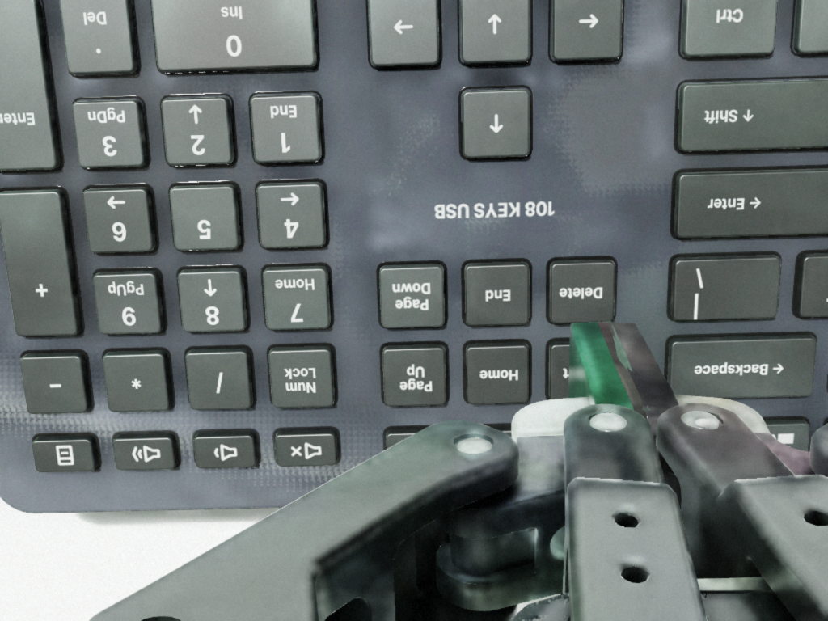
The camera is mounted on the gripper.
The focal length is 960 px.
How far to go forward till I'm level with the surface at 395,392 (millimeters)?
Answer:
45 mm
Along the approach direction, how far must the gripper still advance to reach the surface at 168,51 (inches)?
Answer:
2.0 in
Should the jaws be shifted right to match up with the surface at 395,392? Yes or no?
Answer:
No
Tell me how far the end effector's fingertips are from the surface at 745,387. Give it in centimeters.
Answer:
6.7 cm
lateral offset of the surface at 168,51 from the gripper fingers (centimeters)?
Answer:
Left 8.7 cm
